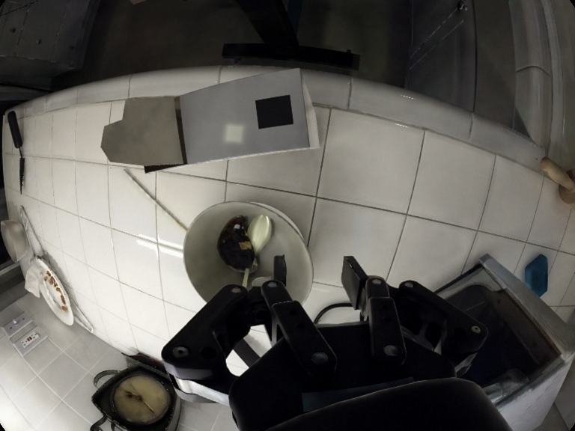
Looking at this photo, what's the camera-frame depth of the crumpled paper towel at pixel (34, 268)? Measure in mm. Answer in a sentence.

Its depth is about 394 mm.

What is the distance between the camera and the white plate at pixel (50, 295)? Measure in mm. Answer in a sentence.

Its depth is about 453 mm.

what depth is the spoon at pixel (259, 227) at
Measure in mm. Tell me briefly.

Roughly 294 mm from the viewpoint.

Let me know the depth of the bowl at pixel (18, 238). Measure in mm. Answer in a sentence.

That's 403 mm.

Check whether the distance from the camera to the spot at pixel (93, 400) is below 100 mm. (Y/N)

N

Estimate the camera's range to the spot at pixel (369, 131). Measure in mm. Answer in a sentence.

It's 250 mm away.

